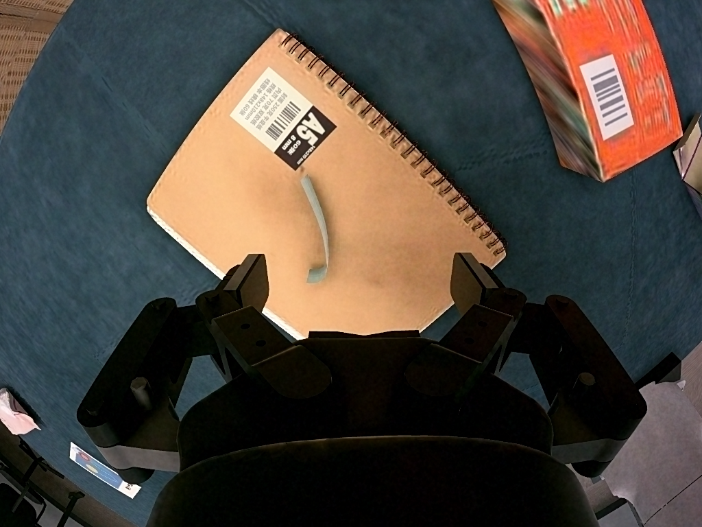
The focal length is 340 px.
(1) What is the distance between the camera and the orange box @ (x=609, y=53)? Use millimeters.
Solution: About 125 millimeters
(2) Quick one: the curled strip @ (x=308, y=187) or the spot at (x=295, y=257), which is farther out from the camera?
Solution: The spot at (x=295, y=257)
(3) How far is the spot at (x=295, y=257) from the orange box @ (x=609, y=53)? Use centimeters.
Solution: About 23.7 centimeters
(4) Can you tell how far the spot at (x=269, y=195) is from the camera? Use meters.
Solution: About 0.203 meters
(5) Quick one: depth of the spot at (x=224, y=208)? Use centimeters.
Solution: About 20.6 centimeters
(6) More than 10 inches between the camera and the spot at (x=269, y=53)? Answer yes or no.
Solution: No
